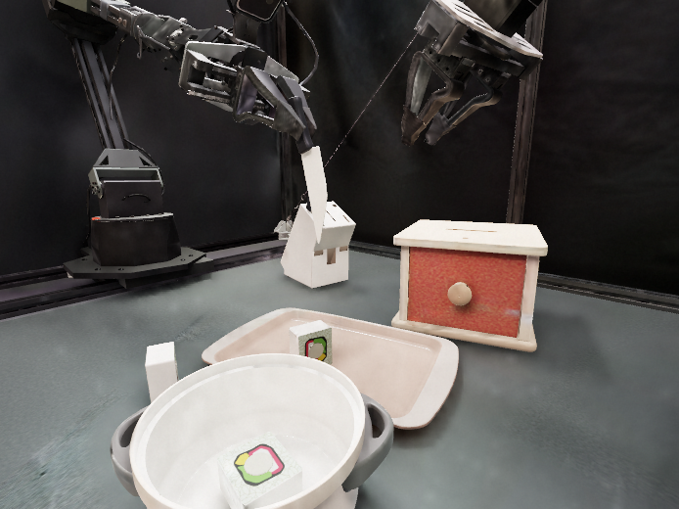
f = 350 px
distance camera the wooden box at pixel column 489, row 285 About 0.369 metres.
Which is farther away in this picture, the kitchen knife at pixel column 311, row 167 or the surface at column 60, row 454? The kitchen knife at pixel column 311, row 167.
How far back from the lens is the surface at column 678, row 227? About 0.463 metres.
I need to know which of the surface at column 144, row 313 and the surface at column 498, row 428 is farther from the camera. The surface at column 144, row 313.
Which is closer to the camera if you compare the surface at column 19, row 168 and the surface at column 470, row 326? The surface at column 470, row 326.
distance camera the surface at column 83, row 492 About 0.204 metres.
